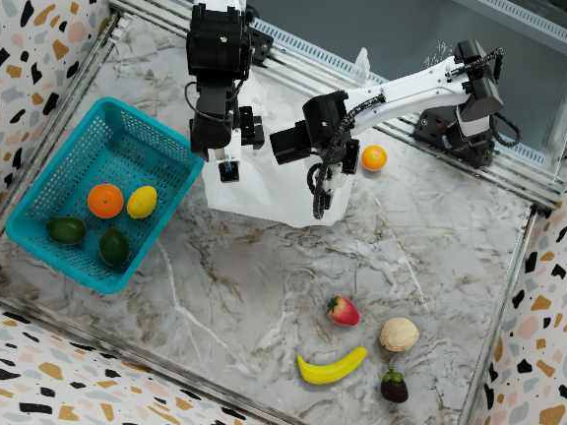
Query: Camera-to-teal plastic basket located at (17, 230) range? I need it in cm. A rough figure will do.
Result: 79 cm
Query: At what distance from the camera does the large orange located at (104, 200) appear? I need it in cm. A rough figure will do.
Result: 85 cm
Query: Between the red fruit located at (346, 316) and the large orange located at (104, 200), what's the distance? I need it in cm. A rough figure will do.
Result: 58 cm
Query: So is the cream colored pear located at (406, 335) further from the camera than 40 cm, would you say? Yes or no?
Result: Yes
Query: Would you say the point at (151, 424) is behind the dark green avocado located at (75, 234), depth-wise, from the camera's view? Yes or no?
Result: No
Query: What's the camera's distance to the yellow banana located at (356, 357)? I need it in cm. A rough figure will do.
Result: 89 cm
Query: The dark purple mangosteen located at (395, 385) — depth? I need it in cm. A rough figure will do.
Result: 86 cm
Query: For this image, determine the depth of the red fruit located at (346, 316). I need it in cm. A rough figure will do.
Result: 88 cm
